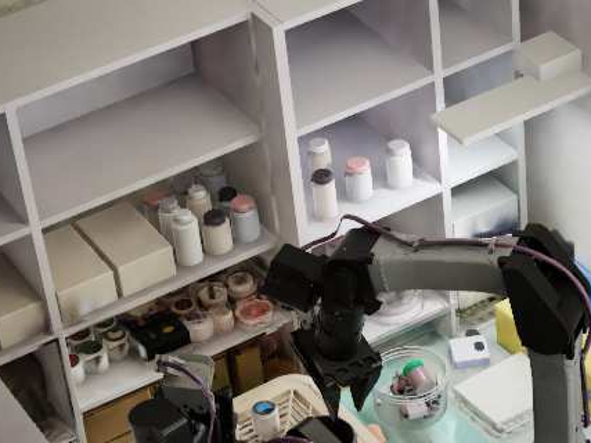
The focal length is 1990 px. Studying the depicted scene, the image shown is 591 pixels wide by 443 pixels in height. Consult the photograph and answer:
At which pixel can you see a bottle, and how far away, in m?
[220,238], 2.671 m

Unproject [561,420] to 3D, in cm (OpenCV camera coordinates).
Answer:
(31.7, 23.7, 237.8)

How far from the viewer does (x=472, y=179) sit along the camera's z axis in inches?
113.20

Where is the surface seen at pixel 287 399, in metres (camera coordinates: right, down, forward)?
(-0.011, 0.243, 2.720)

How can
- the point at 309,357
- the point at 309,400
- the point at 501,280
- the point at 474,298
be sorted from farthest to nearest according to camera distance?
the point at 474,298, the point at 309,400, the point at 309,357, the point at 501,280

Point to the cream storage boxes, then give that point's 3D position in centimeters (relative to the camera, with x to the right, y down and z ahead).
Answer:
(80, 283), at (-27.8, 8.0, 258.7)

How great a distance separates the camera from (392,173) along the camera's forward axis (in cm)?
273.1

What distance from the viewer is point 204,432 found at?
2.425 m

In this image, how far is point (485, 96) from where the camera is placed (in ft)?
8.684

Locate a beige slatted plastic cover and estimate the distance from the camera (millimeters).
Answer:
(306,382), 2738 millimeters

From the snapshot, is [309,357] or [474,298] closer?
[309,357]

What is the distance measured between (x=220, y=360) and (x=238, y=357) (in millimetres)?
28

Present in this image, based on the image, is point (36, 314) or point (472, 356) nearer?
point (36, 314)

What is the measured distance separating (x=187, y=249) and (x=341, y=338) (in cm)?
30.1

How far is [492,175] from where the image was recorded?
9.461 feet

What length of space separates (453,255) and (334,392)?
28.7 cm

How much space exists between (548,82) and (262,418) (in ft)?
1.930

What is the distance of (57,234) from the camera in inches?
105.50

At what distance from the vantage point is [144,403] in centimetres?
235.3

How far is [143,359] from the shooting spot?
2742 mm
